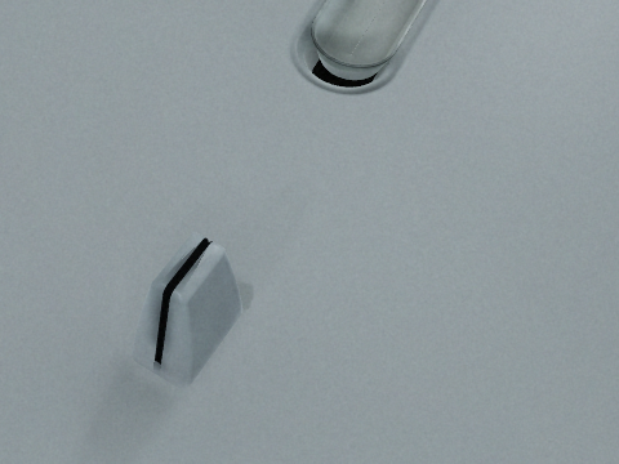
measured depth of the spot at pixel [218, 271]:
39.0 cm
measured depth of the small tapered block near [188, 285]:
37.6 cm
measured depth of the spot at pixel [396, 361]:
43.6 cm
